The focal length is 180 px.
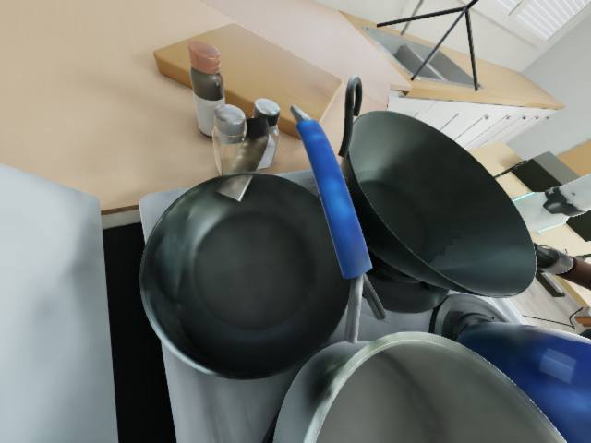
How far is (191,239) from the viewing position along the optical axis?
168mm

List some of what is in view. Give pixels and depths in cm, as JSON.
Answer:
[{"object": "small frying pan", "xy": [245, 241], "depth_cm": 18.8}, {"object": "black wok", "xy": [440, 202], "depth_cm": 28.5}, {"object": "steel saucepan", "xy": [422, 365], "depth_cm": 14.5}, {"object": "spice jar", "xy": [211, 78], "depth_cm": 21.5}]

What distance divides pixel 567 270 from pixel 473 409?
0.199m

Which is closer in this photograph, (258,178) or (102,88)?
(258,178)

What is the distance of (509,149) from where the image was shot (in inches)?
43.43

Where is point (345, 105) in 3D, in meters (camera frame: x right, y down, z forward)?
(0.046, -0.106, 0.163)

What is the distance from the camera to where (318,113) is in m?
0.359

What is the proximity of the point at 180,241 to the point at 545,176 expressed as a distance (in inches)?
59.75

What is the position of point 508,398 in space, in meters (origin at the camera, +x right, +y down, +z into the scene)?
(0.123, 0.102, 0.103)

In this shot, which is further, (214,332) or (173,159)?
(173,159)

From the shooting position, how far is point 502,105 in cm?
126.8

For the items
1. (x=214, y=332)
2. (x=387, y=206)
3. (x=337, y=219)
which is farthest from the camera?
(x=387, y=206)

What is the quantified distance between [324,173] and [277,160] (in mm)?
207

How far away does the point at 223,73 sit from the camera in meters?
0.325

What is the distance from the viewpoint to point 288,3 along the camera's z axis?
0.718 m

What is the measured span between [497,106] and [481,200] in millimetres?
1688

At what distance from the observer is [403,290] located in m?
0.237

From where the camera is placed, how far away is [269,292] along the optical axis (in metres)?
0.173
